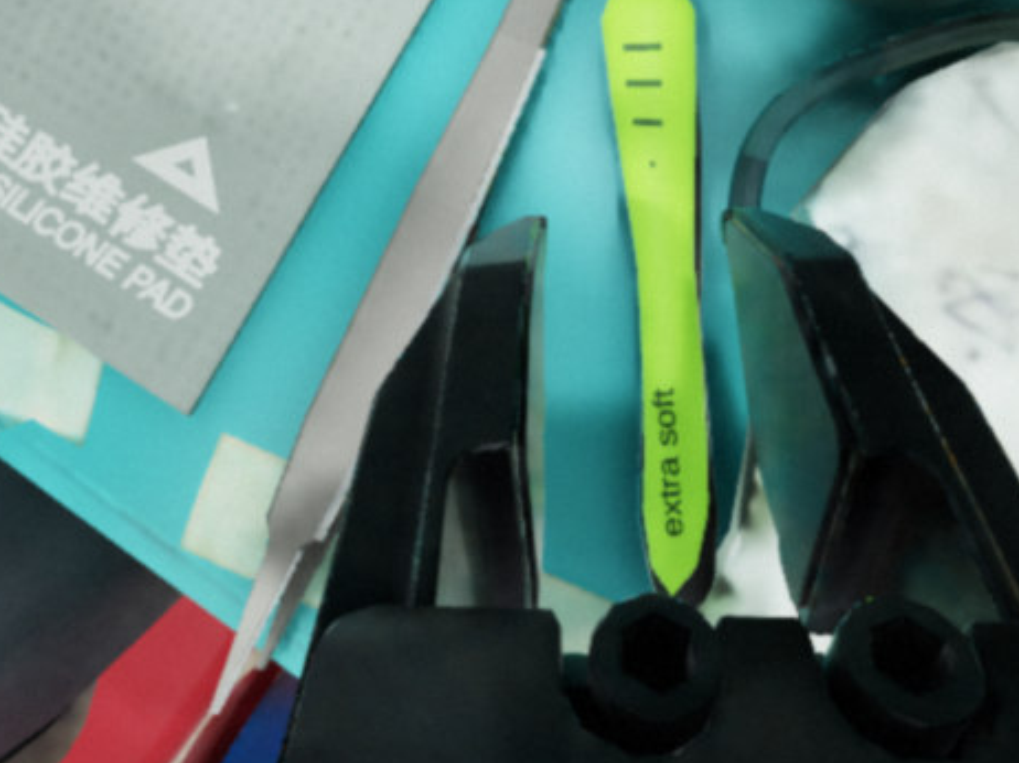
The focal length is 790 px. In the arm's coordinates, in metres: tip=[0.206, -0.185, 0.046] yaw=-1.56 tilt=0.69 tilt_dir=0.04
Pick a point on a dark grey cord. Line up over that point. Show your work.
Dark grey cord: pixel (742, 192)
Where the gripper would land: (623, 249)
Gap right in the image ≈ 0.022 m
Gap up in the image ≈ 0.010 m
Image right, in the arm's axes = (cos(yaw), sin(yaw)) = (cos(-1.56), sin(-1.56)) = (0.011, -1.000)
Image up, in the arm's axes = (-sin(yaw), cos(yaw)) = (1.000, 0.011)
Move = gap right × image right + gap up × image up = 0.022 × (0.011, -1.000) + 0.010 × (1.000, 0.011) = (0.010, -0.022) m
New position = tip + move = (0.206, -0.185) + (0.010, -0.022) = (0.216, -0.207) m
Distance to move = √(0.010² + (-0.022)²) = 0.024 m
Lined up already (within 0.02 m)? 0.024 ≥ 0.02, so no
